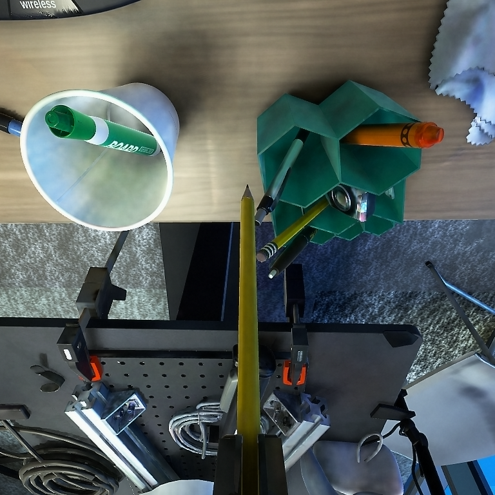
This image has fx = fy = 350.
Q: How far do you have to raise or lower the gripper, in its own frame, to point straight at the orange writing utensil near (387,135)?
A: 8.8cm up
B: 8.8cm down
A: A
Q: need to line up on the green cylinder near (117,138), how much each way
A: 8.9cm left and 8.5cm down
B: 8.9cm right and 8.5cm up
C: 8.9cm right and 8.5cm down
D: 8.9cm left and 8.5cm up
A: D
Q: What's the distance from the claw tips to the thin pen near (277,186)?
A: 10.6cm
B: 16.9cm
A: B
Q: How far must the end effector move forward until its tips are level with the orange writing utensil near (387,135)?
A: 8.5cm
B: 53.0cm
C: 15.6cm
D: 28.8cm
A: C
Q: The green cylinder near (117,138): still ahead of the fingertips after they advance 10cm in the direction they face?
A: Yes
B: No
A: A
